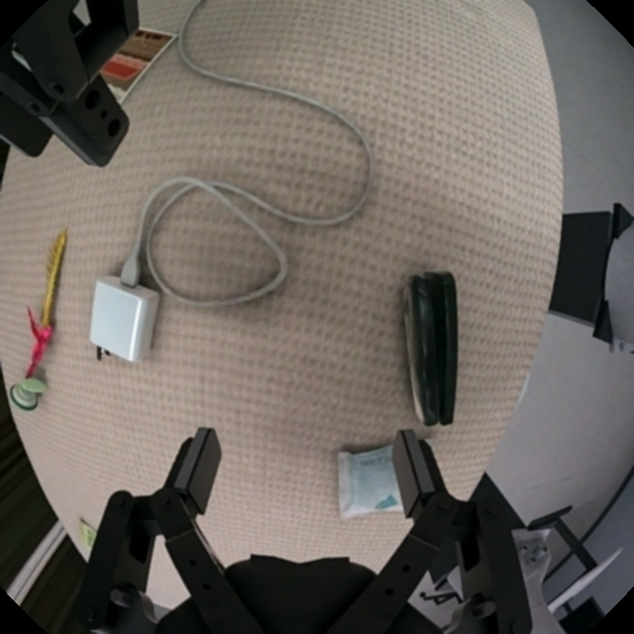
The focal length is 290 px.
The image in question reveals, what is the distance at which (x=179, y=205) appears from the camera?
185 millimetres

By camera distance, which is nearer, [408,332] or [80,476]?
[408,332]

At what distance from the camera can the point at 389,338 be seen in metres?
0.213

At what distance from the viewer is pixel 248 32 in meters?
0.152

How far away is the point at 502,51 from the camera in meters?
0.156

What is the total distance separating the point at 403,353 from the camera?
0.217 metres

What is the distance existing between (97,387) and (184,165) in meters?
0.217

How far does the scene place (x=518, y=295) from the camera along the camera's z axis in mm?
211

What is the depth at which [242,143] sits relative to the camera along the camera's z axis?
0.178m

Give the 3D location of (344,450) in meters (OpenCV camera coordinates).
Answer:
(0.024, 0.118, 0.234)

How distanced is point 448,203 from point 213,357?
217 millimetres

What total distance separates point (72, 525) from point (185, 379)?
1.473 ft

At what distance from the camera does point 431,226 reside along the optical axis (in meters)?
0.196

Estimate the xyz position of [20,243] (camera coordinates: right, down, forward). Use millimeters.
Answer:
(-314, -78, 178)

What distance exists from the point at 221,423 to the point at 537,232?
0.330 metres

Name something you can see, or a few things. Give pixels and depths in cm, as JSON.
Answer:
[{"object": "white power adapter", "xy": [112, 319], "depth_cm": 17.3}, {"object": "colourful toy", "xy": [26, 398], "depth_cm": 18.9}, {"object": "charging cable", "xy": [221, 197], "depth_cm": 14.4}, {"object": "cable plug", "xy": [130, 277], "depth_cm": 17.8}]

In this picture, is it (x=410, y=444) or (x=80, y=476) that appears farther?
(x=80, y=476)

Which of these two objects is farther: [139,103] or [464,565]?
[139,103]
